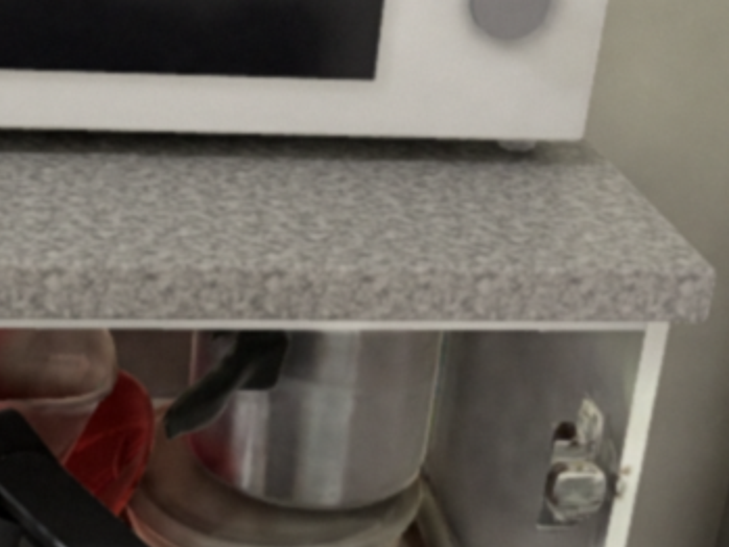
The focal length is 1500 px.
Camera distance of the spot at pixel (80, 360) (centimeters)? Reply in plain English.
Depth: 114.3 cm.

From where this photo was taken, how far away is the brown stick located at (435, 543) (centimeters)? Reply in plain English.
Estimated at 114.7 cm.

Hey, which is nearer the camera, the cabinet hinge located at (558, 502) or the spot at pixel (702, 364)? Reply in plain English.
That's the cabinet hinge located at (558, 502).

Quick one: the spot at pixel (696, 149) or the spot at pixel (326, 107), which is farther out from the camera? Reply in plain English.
The spot at pixel (696, 149), by depth.

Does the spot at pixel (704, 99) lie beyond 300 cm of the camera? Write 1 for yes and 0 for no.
0

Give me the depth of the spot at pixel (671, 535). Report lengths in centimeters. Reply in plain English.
It's 157.4 cm away.

